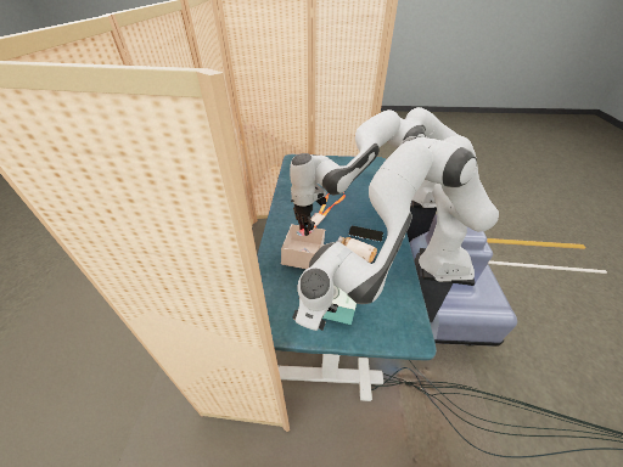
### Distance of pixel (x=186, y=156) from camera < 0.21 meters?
No.

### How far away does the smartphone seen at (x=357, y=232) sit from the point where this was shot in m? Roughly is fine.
1.4 meters.

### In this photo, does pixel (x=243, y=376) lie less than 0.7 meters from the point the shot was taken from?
No.

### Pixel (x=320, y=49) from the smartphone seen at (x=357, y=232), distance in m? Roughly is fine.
1.2 meters.

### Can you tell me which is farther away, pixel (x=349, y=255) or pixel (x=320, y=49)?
Pixel (x=320, y=49).

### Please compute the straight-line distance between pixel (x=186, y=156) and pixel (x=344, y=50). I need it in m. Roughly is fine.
1.7 meters.

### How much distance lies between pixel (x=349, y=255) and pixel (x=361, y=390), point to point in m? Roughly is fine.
1.2 meters.

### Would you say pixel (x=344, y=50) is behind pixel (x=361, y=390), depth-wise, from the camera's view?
Yes.

